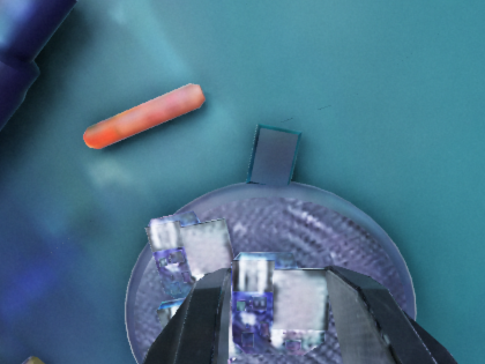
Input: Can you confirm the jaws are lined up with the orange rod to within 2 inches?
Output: no
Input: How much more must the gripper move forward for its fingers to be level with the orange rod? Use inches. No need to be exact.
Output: 1
